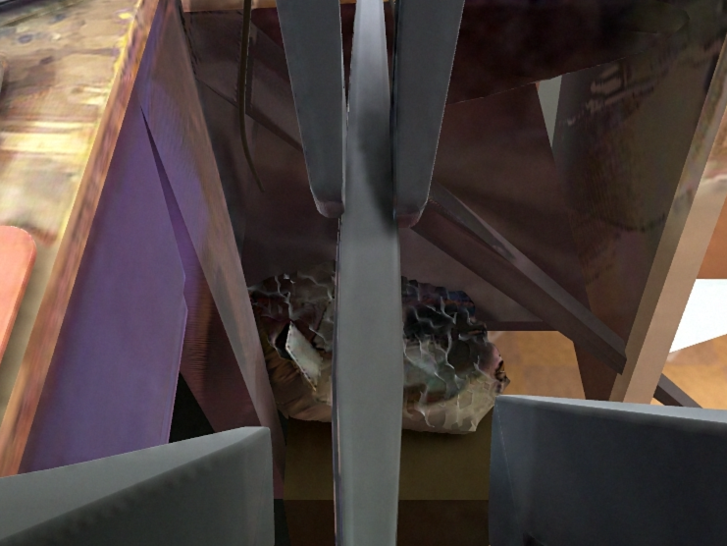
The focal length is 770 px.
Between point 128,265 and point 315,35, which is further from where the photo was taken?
point 128,265

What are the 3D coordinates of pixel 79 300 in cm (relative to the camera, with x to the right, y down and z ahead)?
(-7.5, 0.7, 20.4)

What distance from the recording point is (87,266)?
210 millimetres

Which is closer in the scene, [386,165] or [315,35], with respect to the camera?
[315,35]

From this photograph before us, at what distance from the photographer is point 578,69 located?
1.774ft

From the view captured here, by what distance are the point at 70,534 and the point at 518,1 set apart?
0.569 metres

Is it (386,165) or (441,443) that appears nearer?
(386,165)

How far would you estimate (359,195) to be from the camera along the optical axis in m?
0.100

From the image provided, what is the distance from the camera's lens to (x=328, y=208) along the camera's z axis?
93 mm

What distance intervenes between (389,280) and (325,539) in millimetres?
663

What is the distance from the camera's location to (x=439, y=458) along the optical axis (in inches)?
26.15

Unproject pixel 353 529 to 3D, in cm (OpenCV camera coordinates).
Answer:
(-0.1, 2.3, 6.9)

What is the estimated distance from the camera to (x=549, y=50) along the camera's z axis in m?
0.545

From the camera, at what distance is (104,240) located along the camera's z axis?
22.4 centimetres

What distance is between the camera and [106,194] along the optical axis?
225mm

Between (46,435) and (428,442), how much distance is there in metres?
0.521
